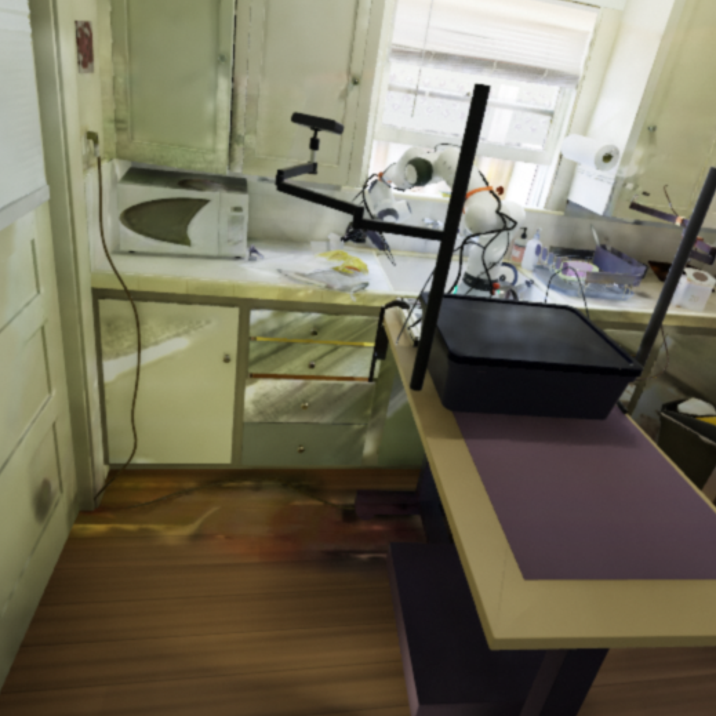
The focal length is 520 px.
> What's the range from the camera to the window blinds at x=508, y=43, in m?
2.02
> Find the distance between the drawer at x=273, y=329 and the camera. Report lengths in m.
1.94
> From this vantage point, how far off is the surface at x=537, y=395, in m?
1.30
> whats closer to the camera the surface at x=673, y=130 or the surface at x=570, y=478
surface at x=570, y=478
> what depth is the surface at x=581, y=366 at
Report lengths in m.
1.24
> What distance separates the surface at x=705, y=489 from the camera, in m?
2.05
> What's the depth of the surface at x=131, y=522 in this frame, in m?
2.07
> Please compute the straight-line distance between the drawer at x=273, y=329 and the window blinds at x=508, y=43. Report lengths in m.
1.54
